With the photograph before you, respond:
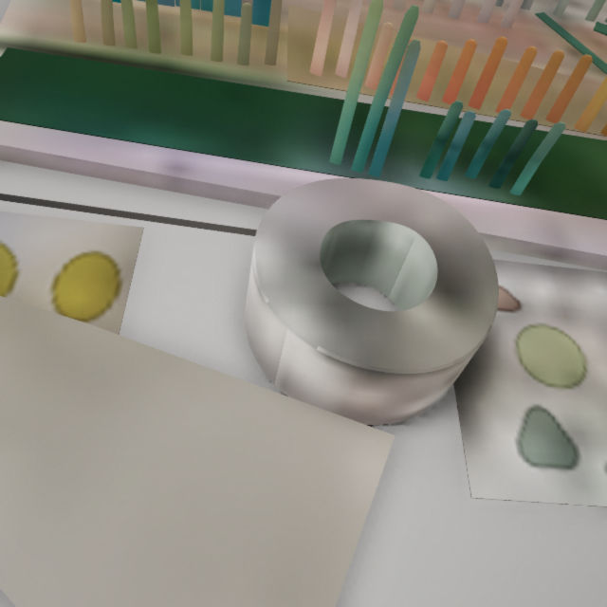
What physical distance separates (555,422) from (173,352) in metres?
0.11

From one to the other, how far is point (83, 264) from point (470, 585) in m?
0.13

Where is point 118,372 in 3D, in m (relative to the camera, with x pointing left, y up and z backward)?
(0.046, -0.017, -0.151)

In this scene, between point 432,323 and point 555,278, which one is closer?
point 432,323

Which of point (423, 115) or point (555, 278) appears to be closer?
point (555, 278)

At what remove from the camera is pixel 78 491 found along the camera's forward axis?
0.13 m

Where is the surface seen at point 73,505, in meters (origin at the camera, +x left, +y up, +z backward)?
(0.050, -0.044, -0.131)

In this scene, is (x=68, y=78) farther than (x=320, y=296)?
Yes

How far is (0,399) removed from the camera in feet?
0.46

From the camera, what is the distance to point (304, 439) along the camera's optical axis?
0.489ft

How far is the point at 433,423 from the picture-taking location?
6.53 inches

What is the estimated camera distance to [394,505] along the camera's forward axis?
0.15 metres

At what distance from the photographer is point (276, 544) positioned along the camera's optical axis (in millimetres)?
133

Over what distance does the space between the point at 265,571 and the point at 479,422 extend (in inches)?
2.80

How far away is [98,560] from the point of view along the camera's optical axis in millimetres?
125

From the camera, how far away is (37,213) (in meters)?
0.19

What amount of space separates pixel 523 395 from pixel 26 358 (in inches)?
5.26

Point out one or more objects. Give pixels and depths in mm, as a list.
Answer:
- white tape roll [418,244]: 167 mm
